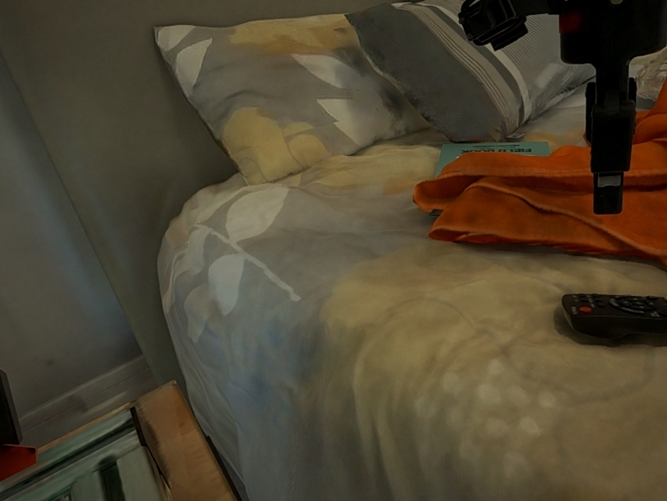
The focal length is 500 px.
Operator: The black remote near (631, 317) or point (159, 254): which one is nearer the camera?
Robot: the black remote near (631, 317)
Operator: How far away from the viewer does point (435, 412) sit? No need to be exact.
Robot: 35 cm
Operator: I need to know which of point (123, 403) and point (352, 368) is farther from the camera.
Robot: point (123, 403)
